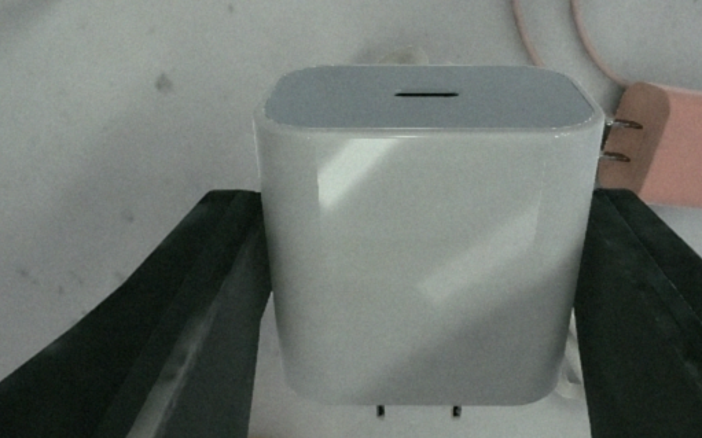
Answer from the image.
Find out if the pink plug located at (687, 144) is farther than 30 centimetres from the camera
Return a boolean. false
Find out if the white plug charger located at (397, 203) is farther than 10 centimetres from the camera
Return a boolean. false
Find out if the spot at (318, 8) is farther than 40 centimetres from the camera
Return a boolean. false
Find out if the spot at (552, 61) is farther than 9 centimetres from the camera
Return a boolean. true
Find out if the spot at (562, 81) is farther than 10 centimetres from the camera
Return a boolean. false
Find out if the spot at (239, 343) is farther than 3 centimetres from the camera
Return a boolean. true
